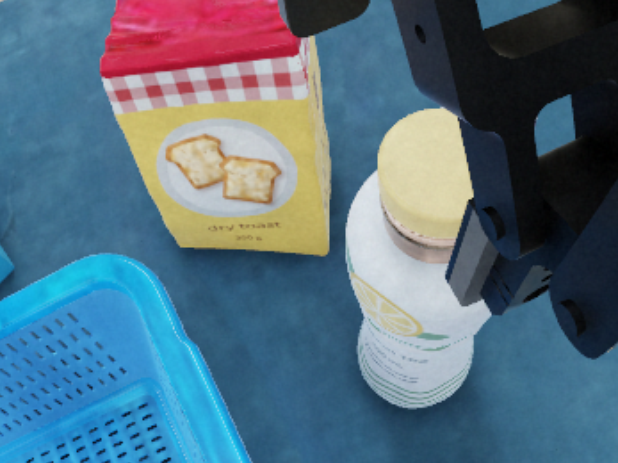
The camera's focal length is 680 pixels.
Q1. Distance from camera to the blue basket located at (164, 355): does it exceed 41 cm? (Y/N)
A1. N

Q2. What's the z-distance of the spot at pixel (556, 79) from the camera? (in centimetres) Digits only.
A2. 8.0

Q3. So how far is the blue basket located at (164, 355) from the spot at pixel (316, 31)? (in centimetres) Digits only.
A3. 18.8

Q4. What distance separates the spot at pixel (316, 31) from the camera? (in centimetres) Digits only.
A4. 16.8

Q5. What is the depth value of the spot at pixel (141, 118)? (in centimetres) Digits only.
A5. 34.4

